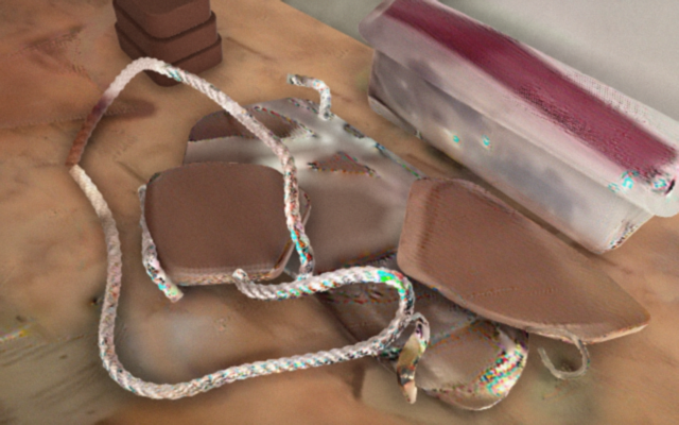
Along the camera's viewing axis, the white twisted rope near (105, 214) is 258 millimeters out.
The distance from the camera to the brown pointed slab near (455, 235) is 259 millimeters.
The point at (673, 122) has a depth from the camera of 255 millimeters.
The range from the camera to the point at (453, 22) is 280 millimeters.
